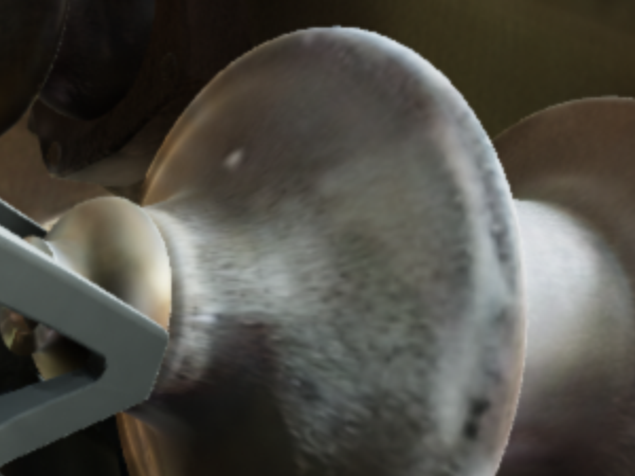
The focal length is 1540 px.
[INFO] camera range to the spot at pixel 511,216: 0.297 m.
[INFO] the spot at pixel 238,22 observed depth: 0.681 m.
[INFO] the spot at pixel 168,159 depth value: 0.359 m.
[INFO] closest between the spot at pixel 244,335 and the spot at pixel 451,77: The spot at pixel 244,335.
